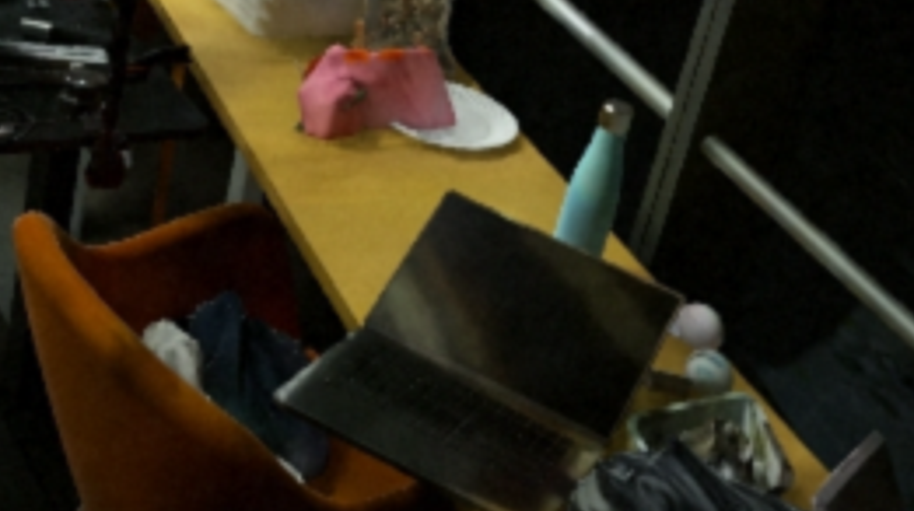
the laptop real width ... 32 cm
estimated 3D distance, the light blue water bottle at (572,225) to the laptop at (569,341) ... 23 cm
